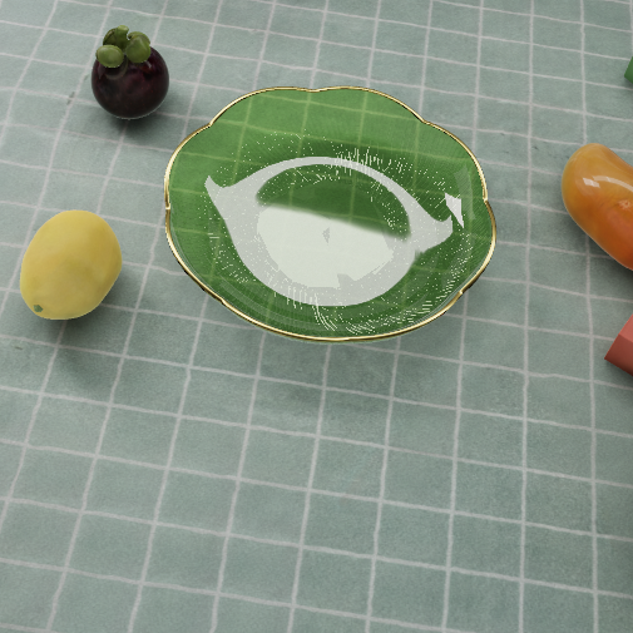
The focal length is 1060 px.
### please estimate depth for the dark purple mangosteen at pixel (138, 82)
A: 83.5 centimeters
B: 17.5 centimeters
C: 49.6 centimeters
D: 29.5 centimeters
A

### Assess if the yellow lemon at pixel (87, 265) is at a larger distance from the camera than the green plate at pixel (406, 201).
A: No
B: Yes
A

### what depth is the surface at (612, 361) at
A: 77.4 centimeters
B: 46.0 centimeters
A

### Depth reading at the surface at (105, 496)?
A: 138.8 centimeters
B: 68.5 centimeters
B

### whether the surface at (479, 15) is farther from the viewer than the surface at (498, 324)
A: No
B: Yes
B

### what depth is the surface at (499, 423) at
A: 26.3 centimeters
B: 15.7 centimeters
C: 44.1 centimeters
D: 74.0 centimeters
D

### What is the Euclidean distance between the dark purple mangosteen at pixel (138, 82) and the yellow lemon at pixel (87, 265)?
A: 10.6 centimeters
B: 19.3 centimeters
B

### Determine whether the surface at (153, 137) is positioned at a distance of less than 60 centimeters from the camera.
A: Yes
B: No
B

